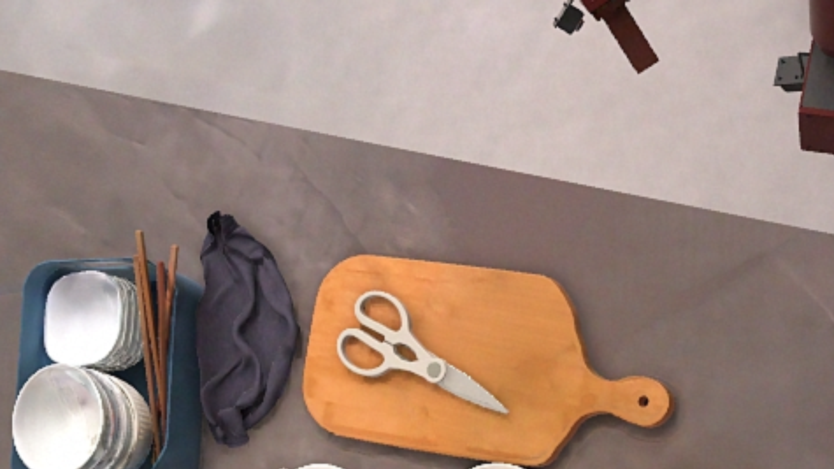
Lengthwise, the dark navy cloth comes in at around 22 cm.
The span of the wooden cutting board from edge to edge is 18 cm.
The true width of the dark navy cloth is 11 cm.
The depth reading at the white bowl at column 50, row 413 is 170 cm.
